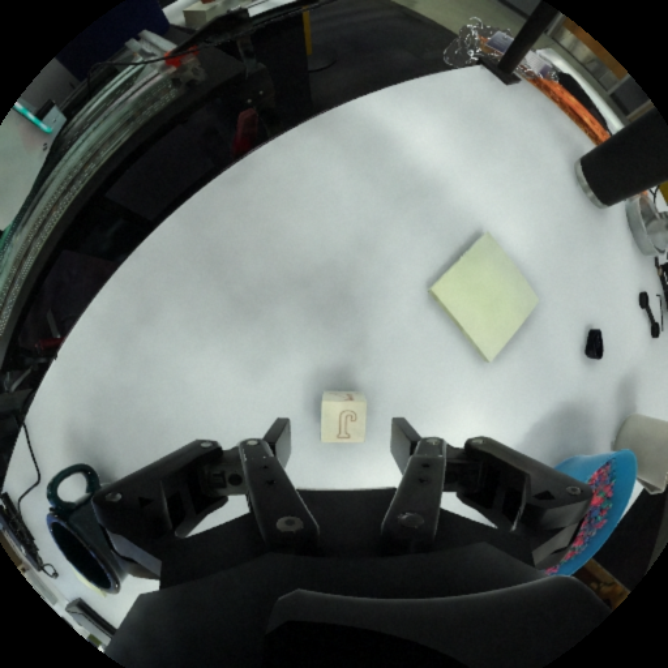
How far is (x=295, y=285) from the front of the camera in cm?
19.9

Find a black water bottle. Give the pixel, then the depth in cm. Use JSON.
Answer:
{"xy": [591, 170], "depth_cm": 16.6}

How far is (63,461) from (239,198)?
1.310ft

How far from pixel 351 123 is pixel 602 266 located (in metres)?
0.317

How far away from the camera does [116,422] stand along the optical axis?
20.1cm

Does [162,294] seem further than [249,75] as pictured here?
No

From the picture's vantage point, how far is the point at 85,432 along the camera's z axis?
0.201m

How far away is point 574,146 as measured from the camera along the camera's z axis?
0.643ft

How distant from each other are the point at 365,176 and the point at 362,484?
25.5cm

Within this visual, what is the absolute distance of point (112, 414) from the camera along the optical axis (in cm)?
20.1

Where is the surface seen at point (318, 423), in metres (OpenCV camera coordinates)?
(-0.011, 0.068, 0.200)

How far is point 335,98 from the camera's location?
3.166 feet

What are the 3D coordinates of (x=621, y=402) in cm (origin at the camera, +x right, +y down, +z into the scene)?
(37.0, 8.8, 19.9)

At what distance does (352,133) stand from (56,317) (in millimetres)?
1801

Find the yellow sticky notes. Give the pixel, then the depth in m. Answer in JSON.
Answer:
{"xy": [476, 305], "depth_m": 0.190}

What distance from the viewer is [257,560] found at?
1.9cm

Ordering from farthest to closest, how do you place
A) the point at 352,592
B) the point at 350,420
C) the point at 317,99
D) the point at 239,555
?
the point at 317,99 → the point at 350,420 → the point at 239,555 → the point at 352,592

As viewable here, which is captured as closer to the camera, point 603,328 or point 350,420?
point 350,420

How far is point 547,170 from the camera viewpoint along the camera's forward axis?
197 millimetres

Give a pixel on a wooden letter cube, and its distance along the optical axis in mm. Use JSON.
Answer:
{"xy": [346, 427], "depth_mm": 170}
